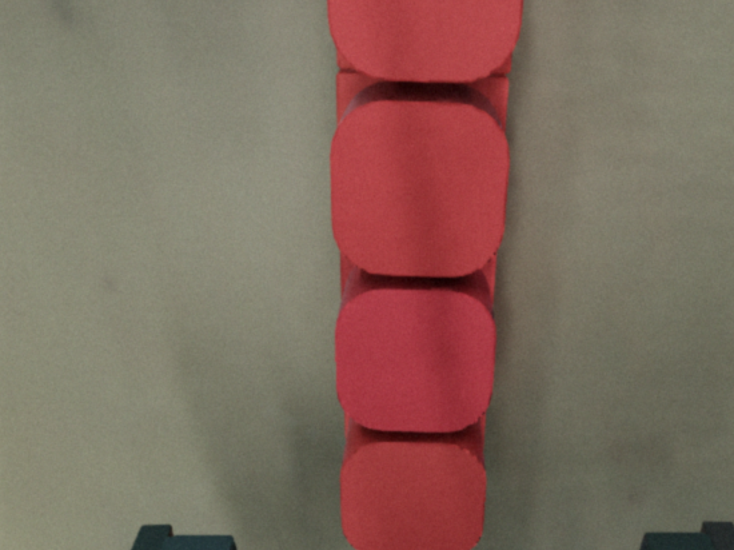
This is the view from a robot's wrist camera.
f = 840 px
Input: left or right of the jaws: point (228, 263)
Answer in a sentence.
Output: To reach point (228, 263), the hand has to go left.
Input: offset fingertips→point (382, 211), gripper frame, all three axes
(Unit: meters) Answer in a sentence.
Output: Reaching point (382, 211) means the fingers travel 0.009 meters to the left, 0.054 meters up and 0.017 meters forward.
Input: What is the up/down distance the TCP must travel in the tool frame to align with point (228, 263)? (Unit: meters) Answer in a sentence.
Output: The gripper's vertical error to point (228, 263), expressed in its own frame, is 0.021 meters up.
